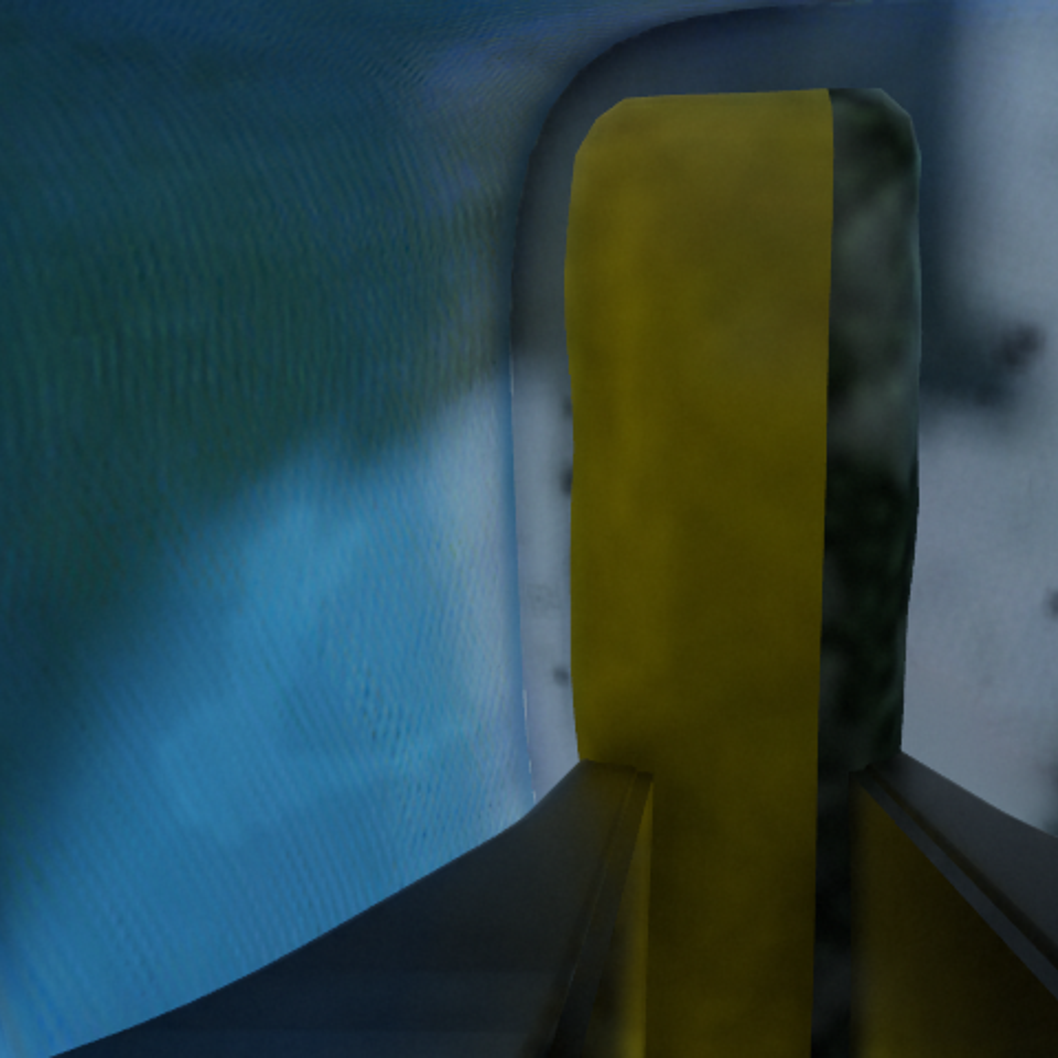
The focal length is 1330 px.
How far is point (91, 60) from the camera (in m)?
0.116
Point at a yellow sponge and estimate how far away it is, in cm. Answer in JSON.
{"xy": [763, 543], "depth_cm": 8.2}
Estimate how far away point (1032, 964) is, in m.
0.050
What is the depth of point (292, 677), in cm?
15.7
